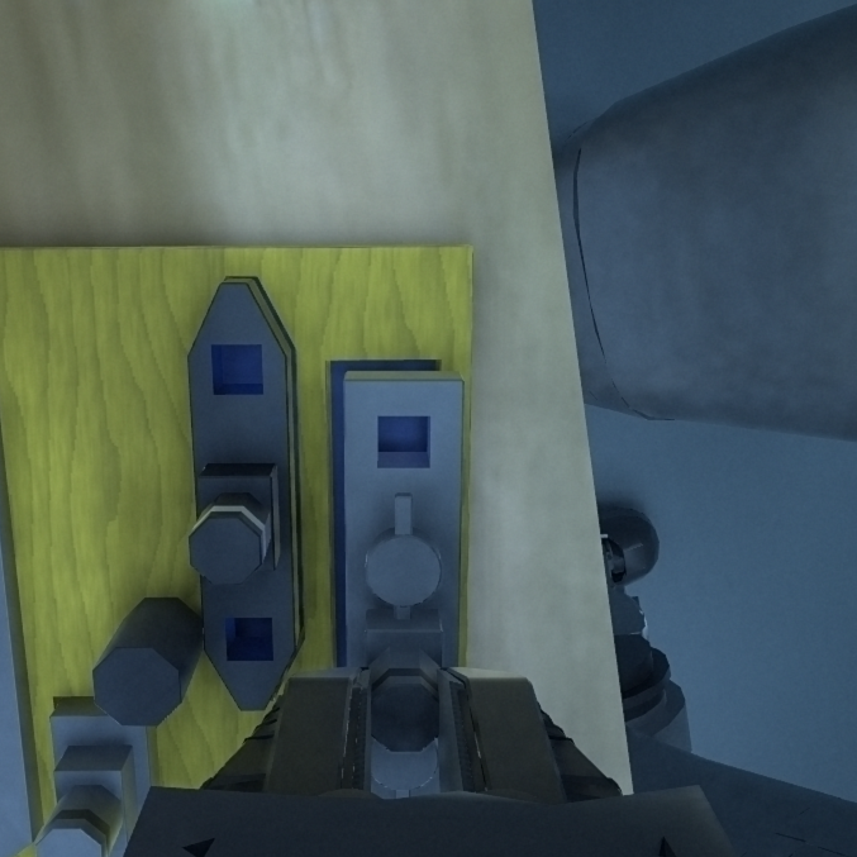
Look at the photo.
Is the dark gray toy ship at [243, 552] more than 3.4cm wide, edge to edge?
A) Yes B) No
B
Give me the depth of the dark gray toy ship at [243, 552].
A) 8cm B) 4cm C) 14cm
C
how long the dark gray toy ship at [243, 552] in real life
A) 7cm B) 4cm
A
